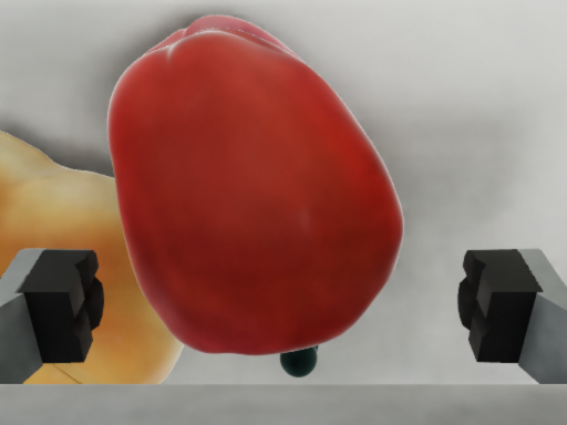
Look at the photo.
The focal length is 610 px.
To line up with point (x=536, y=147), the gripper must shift right.
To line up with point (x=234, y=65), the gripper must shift left.
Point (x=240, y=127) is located 1.3 inches from the end effector's fingertips.
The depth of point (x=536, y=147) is 7.1 inches.
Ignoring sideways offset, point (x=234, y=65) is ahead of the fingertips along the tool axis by 0.9 inches.
